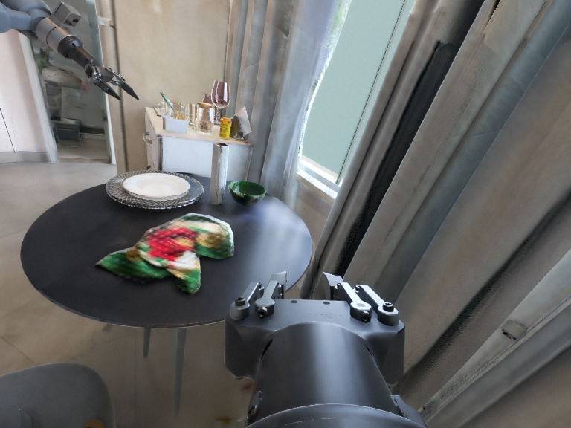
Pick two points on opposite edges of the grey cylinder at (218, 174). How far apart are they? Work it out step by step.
Physical span ≈ 20.8 cm
Edge pixels: (216, 204), (221, 142)
Span in the image = √((221 - 216)² + (204 - 142)²) = 62 px
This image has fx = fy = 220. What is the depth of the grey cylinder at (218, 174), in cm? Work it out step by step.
Distance = focal length × physical span / span in the image = 220 × 20.8 / 62 = 73.8 cm
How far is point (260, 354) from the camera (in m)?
0.092
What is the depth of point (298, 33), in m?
0.723
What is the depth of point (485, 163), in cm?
33.3
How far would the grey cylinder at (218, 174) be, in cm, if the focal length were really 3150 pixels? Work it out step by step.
Distance = focal length × physical span / span in the image = 3150 × 20.8 / 62 = 1056.8 cm
